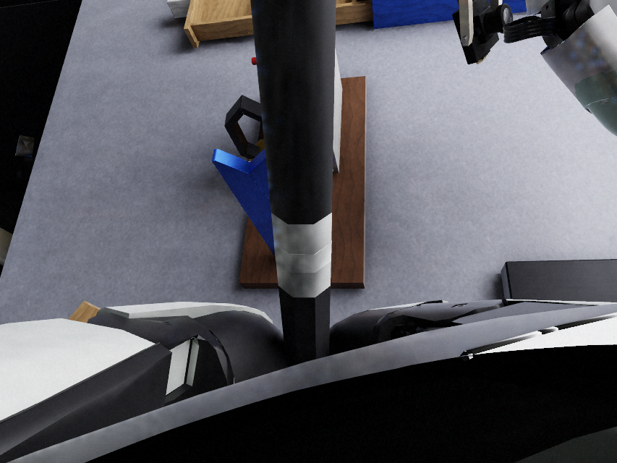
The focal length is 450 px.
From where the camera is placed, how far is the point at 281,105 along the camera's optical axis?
64 millimetres

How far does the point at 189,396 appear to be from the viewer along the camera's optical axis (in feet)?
0.287

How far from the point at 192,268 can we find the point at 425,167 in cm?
19.2

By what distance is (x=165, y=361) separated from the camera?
0.220 feet

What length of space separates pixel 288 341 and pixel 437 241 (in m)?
0.227

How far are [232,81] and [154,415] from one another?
0.428m

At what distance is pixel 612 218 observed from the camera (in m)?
0.296

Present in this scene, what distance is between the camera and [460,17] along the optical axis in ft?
0.800

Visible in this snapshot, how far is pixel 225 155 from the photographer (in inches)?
8.28

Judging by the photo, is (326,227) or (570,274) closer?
(326,227)

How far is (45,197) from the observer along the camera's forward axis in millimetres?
398

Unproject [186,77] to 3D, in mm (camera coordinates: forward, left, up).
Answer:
(431, 116, 148)

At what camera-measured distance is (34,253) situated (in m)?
0.373

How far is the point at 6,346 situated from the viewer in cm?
5.5

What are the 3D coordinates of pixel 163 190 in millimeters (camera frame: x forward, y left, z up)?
(376, 121, 34)

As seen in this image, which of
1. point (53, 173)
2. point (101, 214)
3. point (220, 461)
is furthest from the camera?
point (53, 173)

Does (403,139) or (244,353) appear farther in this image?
(403,139)

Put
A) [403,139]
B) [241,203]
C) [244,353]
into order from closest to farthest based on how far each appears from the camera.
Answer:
[244,353] → [241,203] → [403,139]

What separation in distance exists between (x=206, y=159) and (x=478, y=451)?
383 mm

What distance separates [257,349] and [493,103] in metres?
0.323

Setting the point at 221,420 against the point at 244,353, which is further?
the point at 244,353

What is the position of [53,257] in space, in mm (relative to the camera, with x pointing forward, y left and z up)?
(368, 207, -21)

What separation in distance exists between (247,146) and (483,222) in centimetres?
17.3
